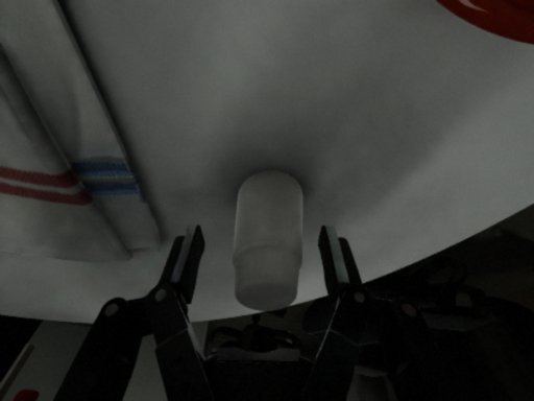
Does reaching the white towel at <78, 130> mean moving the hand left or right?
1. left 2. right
1. left
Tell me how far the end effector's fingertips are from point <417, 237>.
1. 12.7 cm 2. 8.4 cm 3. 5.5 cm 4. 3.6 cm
1. 12.7 cm
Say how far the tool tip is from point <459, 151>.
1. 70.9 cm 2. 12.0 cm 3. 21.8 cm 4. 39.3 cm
2. 12.0 cm
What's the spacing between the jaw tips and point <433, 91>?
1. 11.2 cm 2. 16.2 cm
1. 11.2 cm
